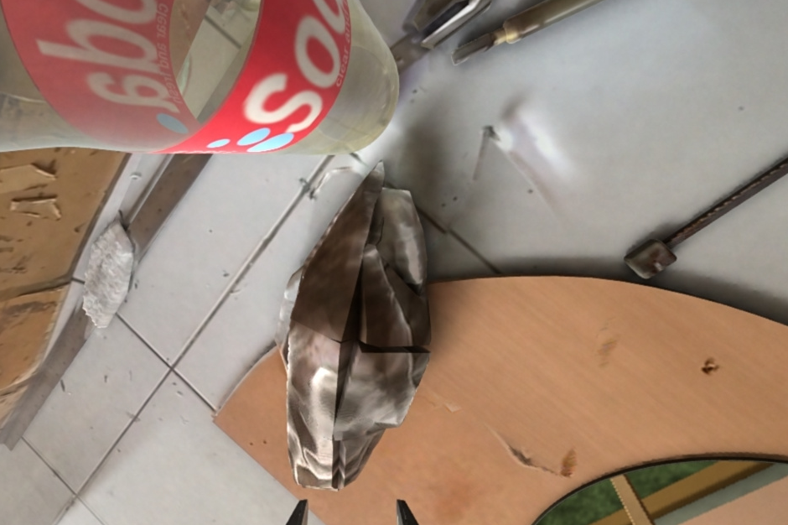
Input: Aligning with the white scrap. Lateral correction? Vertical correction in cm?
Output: 24.9 cm to the left, 3.4 cm up.
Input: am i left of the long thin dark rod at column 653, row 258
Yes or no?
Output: Yes.
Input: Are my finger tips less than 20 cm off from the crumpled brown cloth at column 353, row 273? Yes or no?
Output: Yes.
